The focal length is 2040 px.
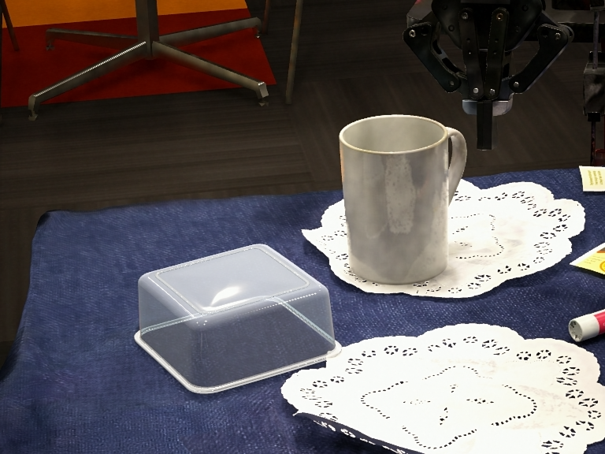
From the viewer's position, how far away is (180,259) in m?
1.795

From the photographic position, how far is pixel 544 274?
5.648 ft

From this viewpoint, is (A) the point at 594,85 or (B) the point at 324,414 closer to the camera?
(B) the point at 324,414

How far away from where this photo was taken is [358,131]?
1.730m

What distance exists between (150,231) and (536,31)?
0.465m

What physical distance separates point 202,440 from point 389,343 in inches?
7.84

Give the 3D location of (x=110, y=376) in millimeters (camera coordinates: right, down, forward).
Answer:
(-149, 116, 1587)

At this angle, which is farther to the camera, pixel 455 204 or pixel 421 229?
pixel 455 204

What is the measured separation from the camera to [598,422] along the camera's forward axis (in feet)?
4.843

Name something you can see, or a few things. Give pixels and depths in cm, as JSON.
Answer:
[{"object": "clear plastic container", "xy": [253, 321], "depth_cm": 155.2}, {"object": "mug", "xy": [404, 193], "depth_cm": 167.3}, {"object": "white doily", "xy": [520, 248], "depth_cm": 175.5}, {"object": "marker", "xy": [576, 330], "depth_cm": 160.0}]

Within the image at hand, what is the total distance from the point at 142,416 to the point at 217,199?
0.425 metres

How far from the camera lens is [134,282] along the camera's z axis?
1.753 meters

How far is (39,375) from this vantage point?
1579mm

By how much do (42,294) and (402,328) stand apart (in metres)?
0.319

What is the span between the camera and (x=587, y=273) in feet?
5.640

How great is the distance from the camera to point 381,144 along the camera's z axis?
5.726 ft

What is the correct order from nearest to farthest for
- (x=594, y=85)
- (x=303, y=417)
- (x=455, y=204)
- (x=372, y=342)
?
(x=303, y=417) < (x=372, y=342) < (x=455, y=204) < (x=594, y=85)

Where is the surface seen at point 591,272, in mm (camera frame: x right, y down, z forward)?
(244, 38, 1722)
